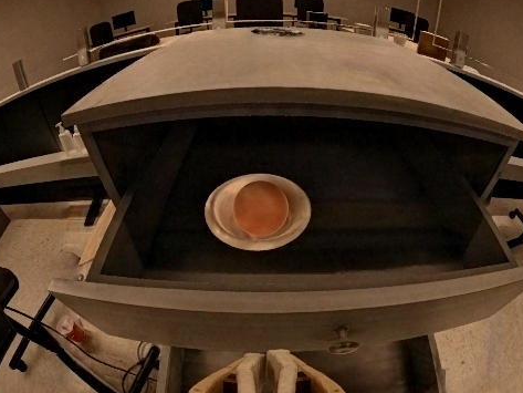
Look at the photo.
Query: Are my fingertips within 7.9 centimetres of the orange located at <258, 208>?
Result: No.
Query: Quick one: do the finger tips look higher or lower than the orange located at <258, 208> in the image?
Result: Lower.
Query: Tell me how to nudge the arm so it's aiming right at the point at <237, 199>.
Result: Left 4.1 centimetres / up 15.6 centimetres.
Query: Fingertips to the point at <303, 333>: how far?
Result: About 6.4 centimetres.
